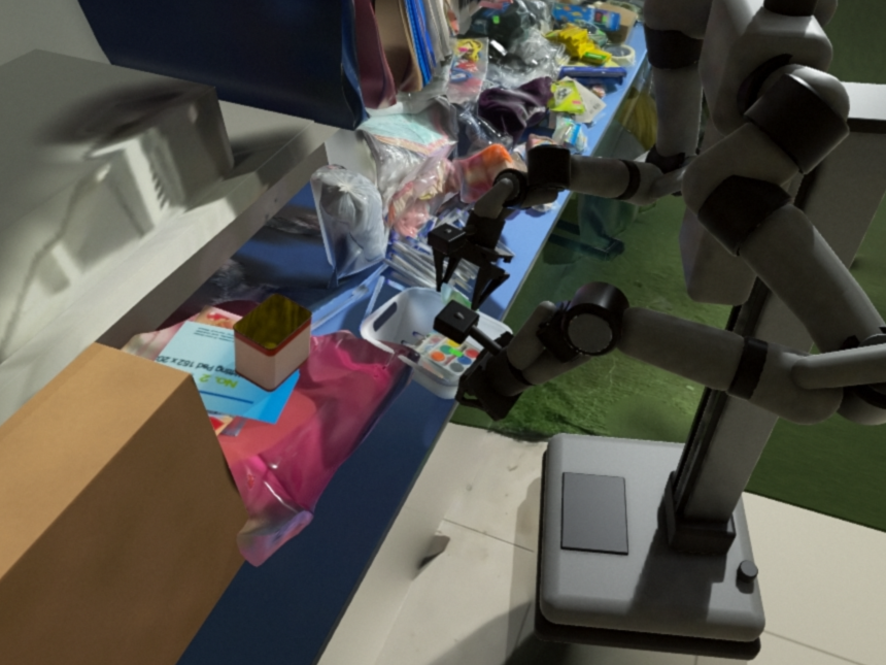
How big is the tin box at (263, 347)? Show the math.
Actual size: about 14.1 cm
Edges: (236, 373), (306, 309)
Apparent size = sqrt((306 - 236)^2 + (373 - 309)^2) = 95 px
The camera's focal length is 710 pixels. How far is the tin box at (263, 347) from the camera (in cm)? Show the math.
Distance = focal length * actual size / apparent size = 710 * 14.1 / 95 = 105.4 cm
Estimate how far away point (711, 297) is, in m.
1.046
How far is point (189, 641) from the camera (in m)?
0.846
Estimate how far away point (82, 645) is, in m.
0.668
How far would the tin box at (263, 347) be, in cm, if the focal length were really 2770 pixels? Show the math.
Distance = focal length * actual size / apparent size = 2770 * 14.1 / 95 = 411.1 cm
